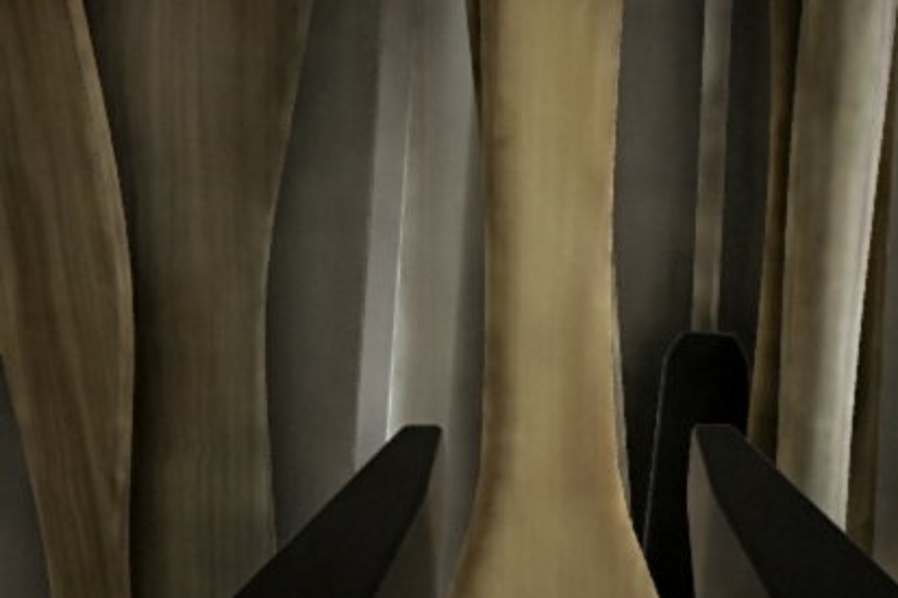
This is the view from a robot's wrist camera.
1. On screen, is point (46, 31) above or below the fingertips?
Above
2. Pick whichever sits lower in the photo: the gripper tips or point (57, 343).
The gripper tips
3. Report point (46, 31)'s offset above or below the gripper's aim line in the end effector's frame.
Up by 1.2 inches
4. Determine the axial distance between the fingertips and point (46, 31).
2.4 inches
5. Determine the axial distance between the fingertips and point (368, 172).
3.4 inches
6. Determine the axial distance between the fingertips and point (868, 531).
1.6 inches
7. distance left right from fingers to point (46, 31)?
Left by 2.9 inches
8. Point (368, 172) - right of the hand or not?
No
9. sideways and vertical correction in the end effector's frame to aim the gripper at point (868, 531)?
Right by 1.9 inches and down by 1.7 inches
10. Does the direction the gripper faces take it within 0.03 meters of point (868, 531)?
No
